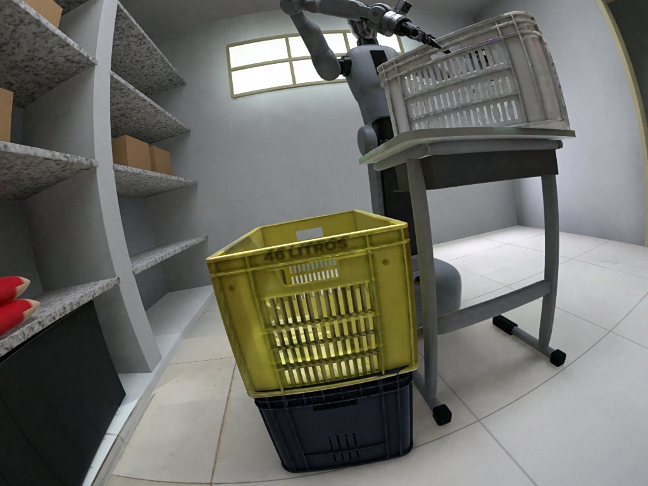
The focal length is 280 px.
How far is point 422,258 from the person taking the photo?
674 mm

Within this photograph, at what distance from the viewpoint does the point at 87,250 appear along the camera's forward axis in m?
0.962

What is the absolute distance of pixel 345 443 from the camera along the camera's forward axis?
576 mm

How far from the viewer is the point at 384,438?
1.897 feet

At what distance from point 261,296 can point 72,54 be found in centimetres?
132.7

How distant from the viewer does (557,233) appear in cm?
69.7

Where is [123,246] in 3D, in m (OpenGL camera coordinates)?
(-0.935, -0.016, -1.099)

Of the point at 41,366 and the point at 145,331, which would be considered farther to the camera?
the point at 145,331

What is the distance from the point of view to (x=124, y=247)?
1104 mm

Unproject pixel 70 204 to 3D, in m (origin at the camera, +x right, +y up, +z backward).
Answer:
(-1.151, 0.174, -0.920)

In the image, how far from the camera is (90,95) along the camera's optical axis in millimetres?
859

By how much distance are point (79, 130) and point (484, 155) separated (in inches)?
61.30

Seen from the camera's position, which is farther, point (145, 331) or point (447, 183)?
point (145, 331)

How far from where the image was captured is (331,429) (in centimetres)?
56.6

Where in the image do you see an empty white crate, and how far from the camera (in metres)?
[530,65], 0.446 metres

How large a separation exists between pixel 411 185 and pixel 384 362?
0.410 meters

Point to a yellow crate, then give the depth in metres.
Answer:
(245, 292), 0.501 metres

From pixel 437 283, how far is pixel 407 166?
0.680 m

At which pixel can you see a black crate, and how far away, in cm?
(321, 428), 56.5 cm

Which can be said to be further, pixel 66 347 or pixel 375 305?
pixel 66 347
